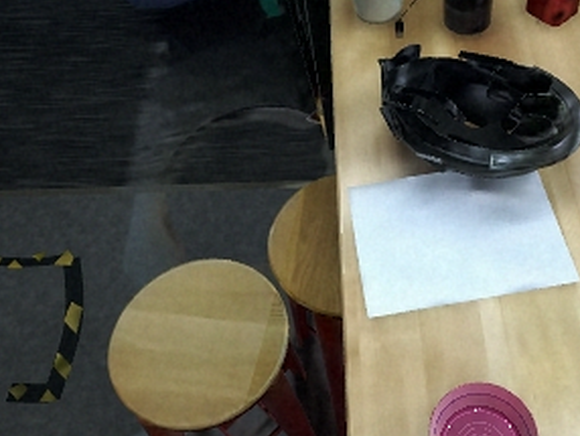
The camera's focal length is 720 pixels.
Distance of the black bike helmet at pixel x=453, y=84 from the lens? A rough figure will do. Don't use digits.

One hundred five centimetres.

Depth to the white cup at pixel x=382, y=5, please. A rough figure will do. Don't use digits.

One hundred twenty-three centimetres.

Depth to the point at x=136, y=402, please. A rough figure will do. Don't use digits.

One hundred twenty-nine centimetres.

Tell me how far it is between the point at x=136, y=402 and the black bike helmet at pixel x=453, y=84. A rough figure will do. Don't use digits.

Seventy-five centimetres.

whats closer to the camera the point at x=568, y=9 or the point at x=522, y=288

The point at x=522, y=288.

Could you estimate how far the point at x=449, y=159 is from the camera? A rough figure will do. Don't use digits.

Ninety-six centimetres.

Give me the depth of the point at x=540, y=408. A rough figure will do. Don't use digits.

Eighty-six centimetres.

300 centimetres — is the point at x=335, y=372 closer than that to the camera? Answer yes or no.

Yes.

